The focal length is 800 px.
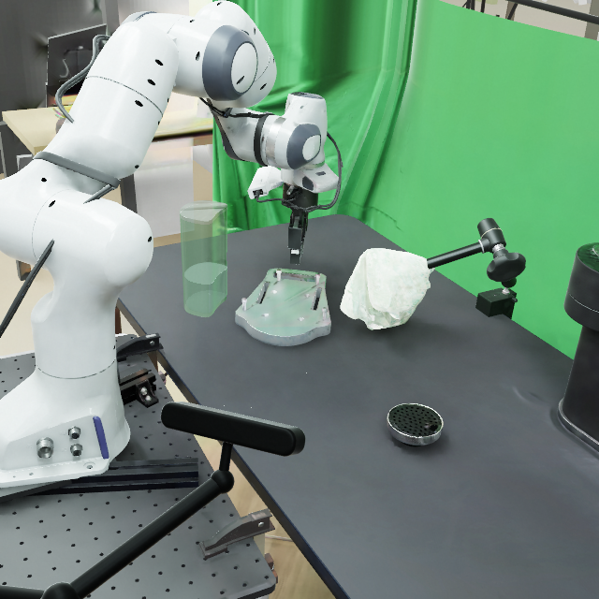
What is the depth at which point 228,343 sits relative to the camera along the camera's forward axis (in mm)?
1516

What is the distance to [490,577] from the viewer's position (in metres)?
1.045

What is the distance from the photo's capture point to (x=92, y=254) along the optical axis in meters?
0.957

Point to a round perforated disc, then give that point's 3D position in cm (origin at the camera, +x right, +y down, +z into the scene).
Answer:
(414, 429), at (18.0, 20.4, 125.6)

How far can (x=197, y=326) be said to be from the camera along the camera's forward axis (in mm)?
1564

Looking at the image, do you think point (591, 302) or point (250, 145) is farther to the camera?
point (250, 145)

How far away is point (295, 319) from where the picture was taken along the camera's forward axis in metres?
1.560

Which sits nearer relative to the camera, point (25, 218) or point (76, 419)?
point (25, 218)

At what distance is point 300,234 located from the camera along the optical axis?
1.629 metres

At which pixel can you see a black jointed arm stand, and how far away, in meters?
(502, 270), 1.434 meters

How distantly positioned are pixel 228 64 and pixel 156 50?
0.104m

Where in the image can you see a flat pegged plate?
[293, 325]

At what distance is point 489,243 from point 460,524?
0.550 m

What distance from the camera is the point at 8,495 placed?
1.082 meters

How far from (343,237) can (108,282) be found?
1.058 metres

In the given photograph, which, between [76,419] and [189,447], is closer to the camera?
[76,419]

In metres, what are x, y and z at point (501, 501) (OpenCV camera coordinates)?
(0.296, 0.296, 1.173)

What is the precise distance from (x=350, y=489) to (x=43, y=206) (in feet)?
1.930

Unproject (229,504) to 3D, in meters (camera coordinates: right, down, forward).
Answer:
(-0.098, 0.289, 1.123)

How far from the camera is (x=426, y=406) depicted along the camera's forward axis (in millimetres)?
1306
